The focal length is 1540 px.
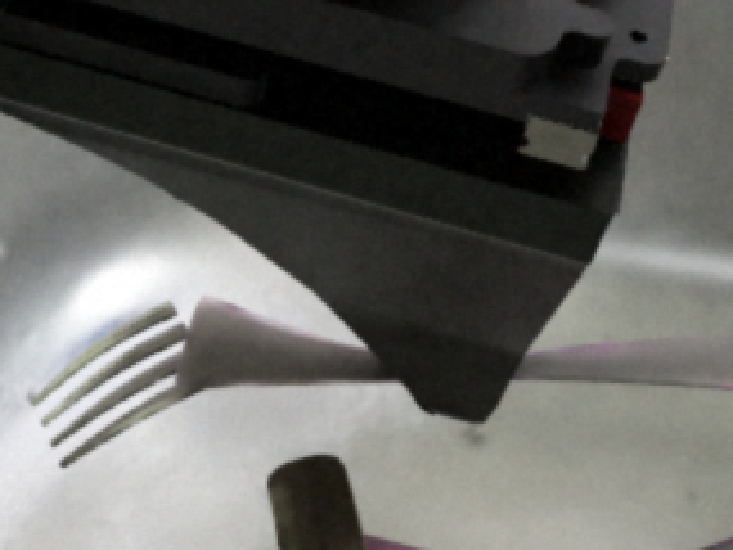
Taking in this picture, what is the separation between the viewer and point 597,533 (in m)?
0.391

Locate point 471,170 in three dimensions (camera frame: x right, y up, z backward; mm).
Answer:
(14, 14, -208)

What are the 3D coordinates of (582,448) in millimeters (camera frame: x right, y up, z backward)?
(57, -46, -410)

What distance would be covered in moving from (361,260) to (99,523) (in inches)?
7.94

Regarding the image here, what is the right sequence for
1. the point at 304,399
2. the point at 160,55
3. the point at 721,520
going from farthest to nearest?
the point at 304,399, the point at 721,520, the point at 160,55

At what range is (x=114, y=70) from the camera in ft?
0.679

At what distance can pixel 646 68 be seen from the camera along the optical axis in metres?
0.203

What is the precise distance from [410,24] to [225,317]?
4.57 inches

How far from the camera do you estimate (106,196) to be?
0.461 m

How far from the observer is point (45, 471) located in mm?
426

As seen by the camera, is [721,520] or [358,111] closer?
[358,111]

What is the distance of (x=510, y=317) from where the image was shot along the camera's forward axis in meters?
0.243

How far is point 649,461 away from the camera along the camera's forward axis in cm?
40.5

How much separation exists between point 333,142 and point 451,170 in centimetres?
1.6

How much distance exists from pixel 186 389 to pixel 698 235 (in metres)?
0.187

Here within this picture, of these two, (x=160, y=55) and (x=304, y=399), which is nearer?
(x=160, y=55)

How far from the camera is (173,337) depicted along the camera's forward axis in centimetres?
29.3
